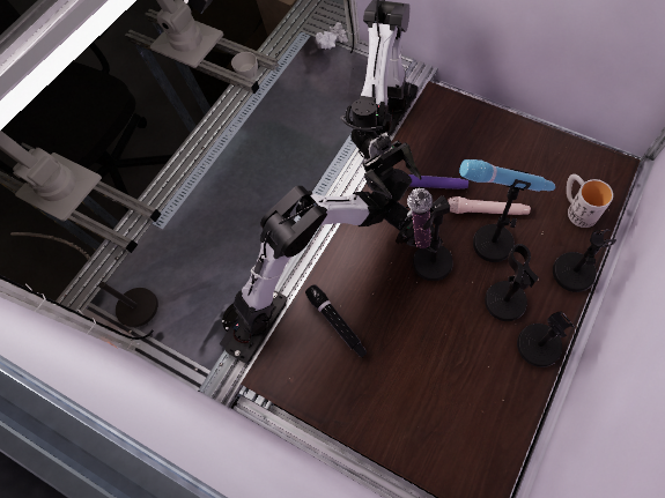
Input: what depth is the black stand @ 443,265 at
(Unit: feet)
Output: 4.4
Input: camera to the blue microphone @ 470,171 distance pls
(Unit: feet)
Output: 3.3
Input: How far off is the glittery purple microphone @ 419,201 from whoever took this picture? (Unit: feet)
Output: 3.2
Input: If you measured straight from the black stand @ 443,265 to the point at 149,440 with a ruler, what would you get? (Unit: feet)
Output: 3.3
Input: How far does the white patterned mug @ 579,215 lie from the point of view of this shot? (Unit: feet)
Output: 4.2
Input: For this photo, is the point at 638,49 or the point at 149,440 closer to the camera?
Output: point at 149,440
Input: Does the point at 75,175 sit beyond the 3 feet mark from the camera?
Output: yes
